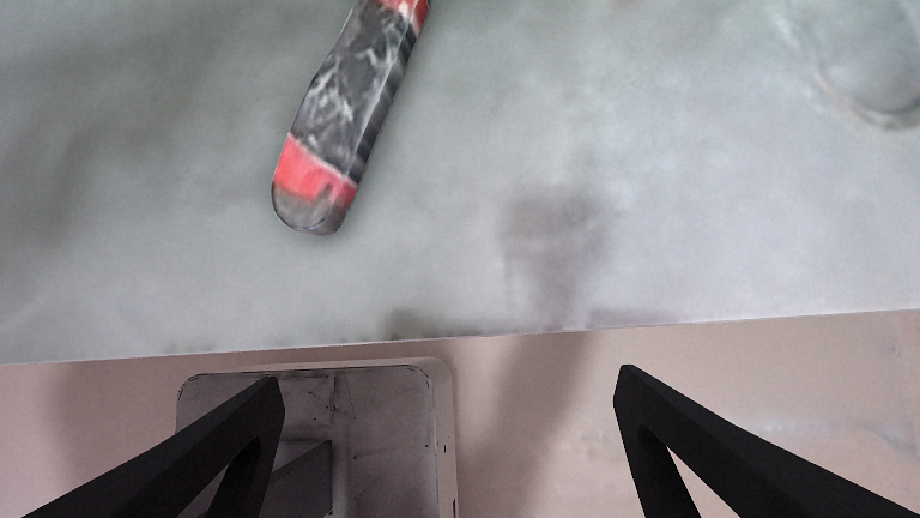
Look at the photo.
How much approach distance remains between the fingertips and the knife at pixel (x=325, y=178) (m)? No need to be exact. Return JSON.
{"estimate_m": 0.12}
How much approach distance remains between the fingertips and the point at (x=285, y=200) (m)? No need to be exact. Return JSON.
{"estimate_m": 0.12}
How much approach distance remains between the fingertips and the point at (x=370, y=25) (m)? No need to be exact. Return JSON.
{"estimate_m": 0.17}
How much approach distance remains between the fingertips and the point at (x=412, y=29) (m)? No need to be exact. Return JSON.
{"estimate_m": 0.17}
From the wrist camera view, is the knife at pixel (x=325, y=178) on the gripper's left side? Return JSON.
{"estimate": true}
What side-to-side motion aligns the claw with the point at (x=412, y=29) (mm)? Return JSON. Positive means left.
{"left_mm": 17}
